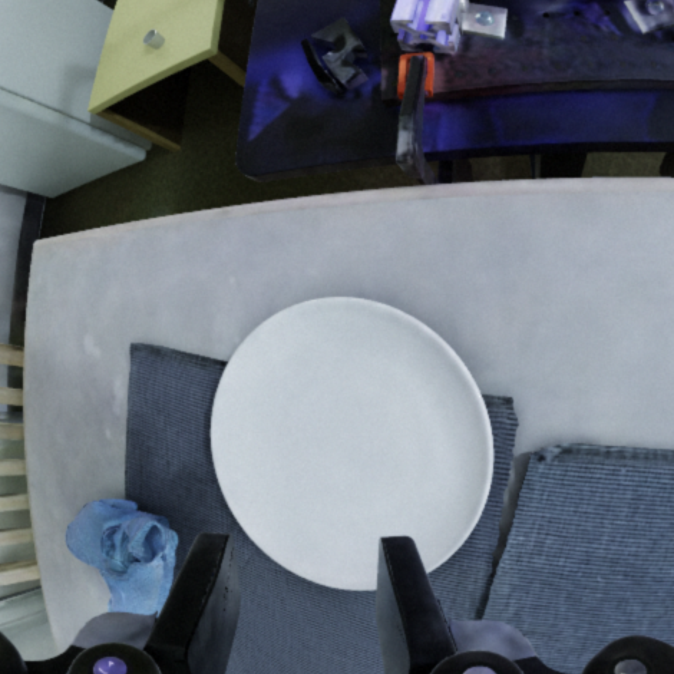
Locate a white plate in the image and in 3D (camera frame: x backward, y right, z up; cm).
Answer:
[337, 439], at (-29.1, 0.1, -6.8)

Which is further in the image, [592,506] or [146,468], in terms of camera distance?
[146,468]

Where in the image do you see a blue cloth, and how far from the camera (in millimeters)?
[134,580], 325 millimeters

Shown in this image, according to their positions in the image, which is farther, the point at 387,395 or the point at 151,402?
the point at 151,402

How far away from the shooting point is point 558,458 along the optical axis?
0.23m

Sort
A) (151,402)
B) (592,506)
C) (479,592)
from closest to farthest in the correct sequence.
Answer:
(592,506) → (479,592) → (151,402)

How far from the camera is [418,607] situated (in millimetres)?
59

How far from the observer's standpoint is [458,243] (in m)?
0.27

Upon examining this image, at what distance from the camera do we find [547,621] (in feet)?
0.77

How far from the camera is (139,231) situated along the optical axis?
1.284ft

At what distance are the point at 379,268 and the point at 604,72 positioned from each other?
0.716 feet

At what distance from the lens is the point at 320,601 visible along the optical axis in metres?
0.30

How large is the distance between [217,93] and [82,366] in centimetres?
126.5

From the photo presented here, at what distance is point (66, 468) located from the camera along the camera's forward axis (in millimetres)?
440

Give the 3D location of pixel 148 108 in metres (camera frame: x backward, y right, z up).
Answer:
(-1.229, -0.622, 0.741)

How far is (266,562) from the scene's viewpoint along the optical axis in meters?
0.32

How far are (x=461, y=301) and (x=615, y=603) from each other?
23.1cm

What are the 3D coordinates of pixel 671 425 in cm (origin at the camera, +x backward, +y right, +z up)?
(-21.2, 20.1, -5.8)

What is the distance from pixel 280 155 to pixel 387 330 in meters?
0.19
